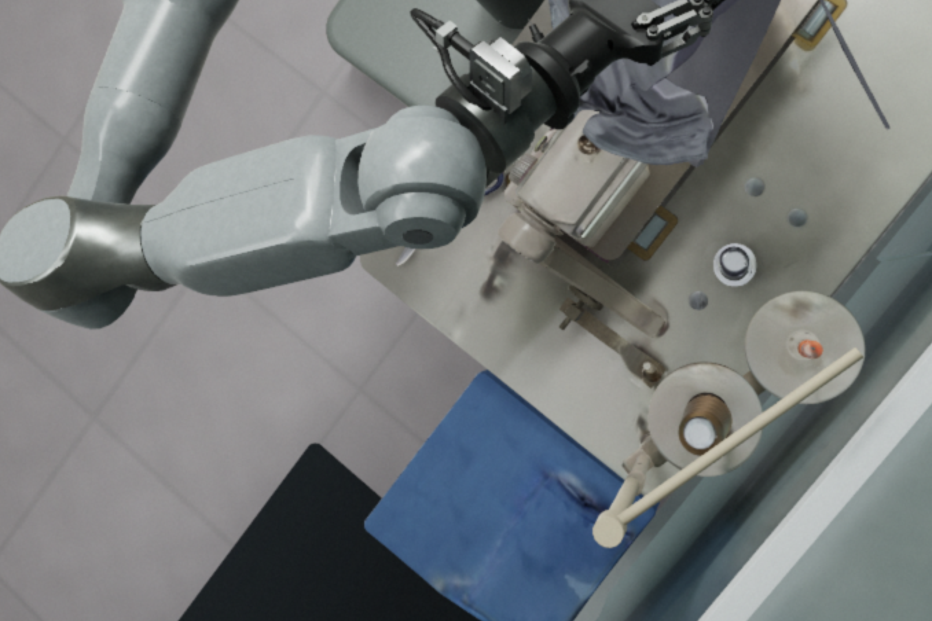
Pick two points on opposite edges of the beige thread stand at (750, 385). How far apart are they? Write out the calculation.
Real span: about 31.5 cm
Endpoints: (626, 475), (852, 313)
Span in the image = sqrt((852 - 626)^2 + (475 - 313)^2) = 278 px
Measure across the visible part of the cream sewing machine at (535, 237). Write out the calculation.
Real span: about 6.6 cm
Endpoints: (508, 217), (552, 250)
Span in the image = sqrt((552 - 508)^2 + (250 - 217)^2) = 55 px
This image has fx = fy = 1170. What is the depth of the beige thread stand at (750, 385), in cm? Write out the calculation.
Depth = focal length * real span / span in the image = 1170 * 31.5 / 278 = 132.6 cm
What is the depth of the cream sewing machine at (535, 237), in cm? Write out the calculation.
Depth = focal length * real span / span in the image = 1170 * 6.6 / 55 = 140.4 cm
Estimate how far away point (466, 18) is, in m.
2.135
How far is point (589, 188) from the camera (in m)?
1.362
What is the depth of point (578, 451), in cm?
160.2
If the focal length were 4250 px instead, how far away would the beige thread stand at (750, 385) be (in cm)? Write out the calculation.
Depth = focal length * real span / span in the image = 4250 * 31.5 / 278 = 481.6 cm
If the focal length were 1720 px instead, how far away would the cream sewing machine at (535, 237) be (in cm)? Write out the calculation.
Depth = focal length * real span / span in the image = 1720 * 6.6 / 55 = 206.4 cm
